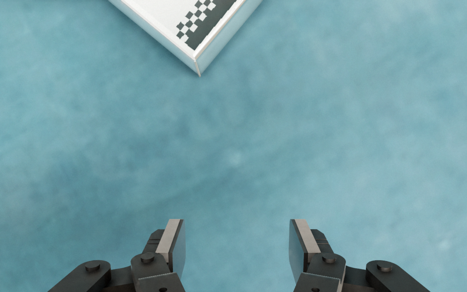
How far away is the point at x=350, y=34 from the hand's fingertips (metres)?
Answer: 0.211 metres
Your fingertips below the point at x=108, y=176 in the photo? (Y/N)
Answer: Y
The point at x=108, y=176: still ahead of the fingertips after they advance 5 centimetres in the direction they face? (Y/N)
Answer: Y
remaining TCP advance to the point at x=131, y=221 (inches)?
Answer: 4.9 inches
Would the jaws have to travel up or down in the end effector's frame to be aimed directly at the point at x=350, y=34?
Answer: up
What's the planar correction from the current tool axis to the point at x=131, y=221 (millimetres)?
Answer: left by 80 millimetres, then down by 42 millimetres
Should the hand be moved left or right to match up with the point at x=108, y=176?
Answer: left
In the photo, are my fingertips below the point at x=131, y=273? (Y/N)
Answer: N
